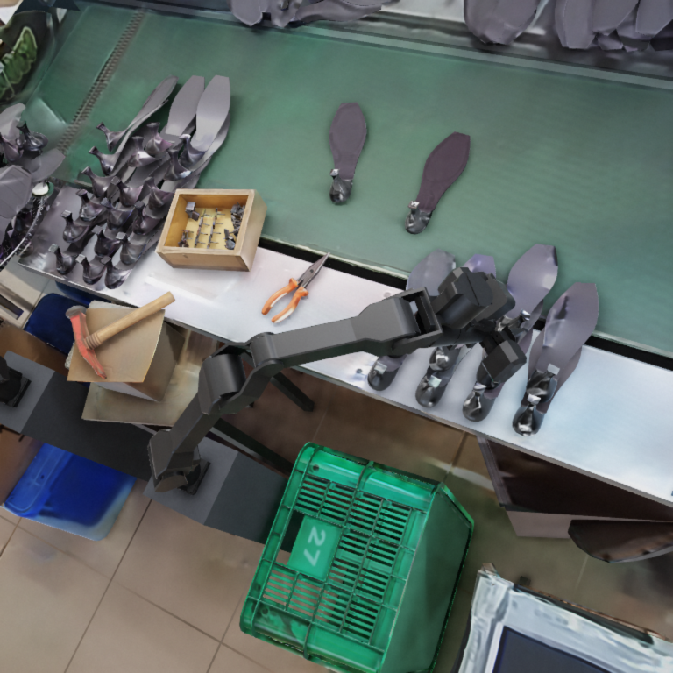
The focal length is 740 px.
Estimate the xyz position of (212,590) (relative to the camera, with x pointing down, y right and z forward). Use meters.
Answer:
(0.720, -0.352, 2.098)

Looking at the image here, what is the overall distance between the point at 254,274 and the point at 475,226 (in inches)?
17.12

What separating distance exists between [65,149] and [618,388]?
1363 millimetres

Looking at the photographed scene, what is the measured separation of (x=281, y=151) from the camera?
1.574m

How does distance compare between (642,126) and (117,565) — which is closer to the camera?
(642,126)

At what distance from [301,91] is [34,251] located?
68.9 cm

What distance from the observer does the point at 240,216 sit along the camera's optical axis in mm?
1492

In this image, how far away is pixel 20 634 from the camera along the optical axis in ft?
7.271

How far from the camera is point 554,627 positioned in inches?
48.98

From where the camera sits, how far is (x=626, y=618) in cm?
178.1

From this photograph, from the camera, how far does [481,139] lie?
4.732 ft

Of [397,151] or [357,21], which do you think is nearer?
[397,151]

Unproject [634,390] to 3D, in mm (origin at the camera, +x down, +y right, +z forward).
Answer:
(85, 470, 1168)

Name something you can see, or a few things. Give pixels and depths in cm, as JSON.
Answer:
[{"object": "green plastic crate", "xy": [416, 630], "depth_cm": 158.7}, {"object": "grey heeled sole", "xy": [425, 393], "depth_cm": 123.3}]

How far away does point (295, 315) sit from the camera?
1.393m

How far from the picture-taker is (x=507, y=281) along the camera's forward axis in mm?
1287

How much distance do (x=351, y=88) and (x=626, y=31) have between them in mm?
550
